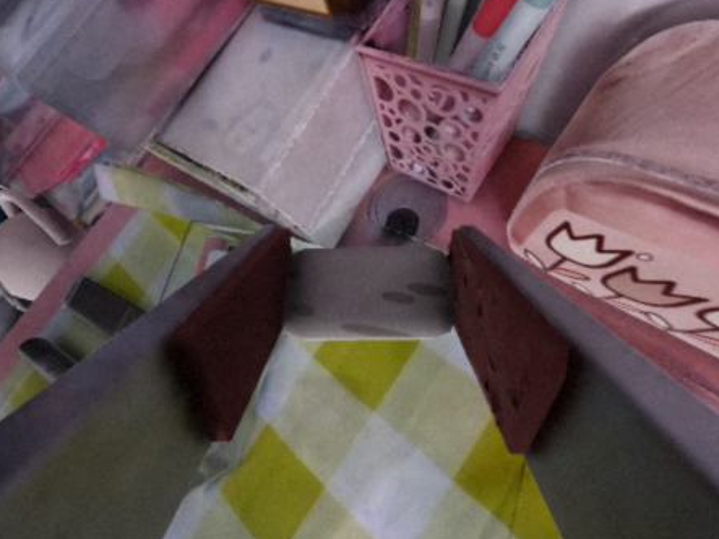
- please estimate depth for the pink pen holder near (463,125)
I need it in centimeters. Use a full sentence.
- The estimated depth of the pink pen holder near (463,125) from the camera is 12.7 cm.
- Out of the translucent storage box near (159,62) and the speckled grey eraser near (404,276), which is closer in? Use a full sentence.
- Comparing the translucent storage box near (159,62) and the speckled grey eraser near (404,276), the smaller distance from the camera belongs to the speckled grey eraser.
- How far is pixel (80,142) to the translucent storage box near (159,62)? I need it in centimeters. Use a full sentence.
- The actual distance between pixel (80,142) and the translucent storage box near (159,62) is close to 30.7 cm.
